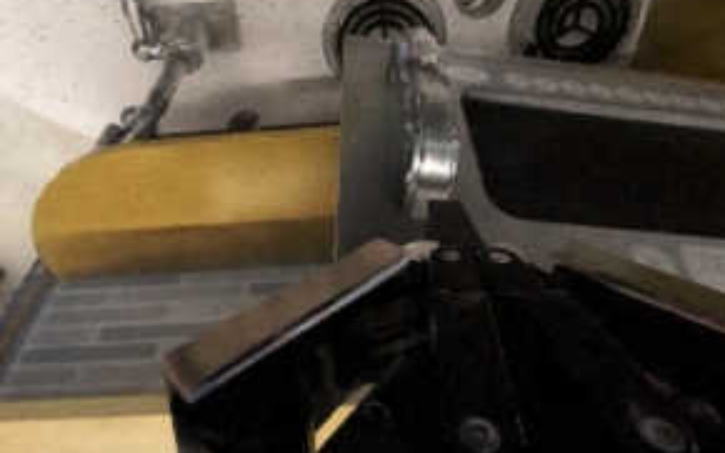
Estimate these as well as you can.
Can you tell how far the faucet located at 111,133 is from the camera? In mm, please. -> about 447 millimeters
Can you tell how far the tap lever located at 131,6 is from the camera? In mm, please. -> about 454 millimeters
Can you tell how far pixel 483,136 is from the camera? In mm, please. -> about 239 millimeters
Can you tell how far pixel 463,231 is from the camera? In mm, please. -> about 140 millimeters
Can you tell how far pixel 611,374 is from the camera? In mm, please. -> about 80 millimeters
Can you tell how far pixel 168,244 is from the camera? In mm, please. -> about 393 millimeters
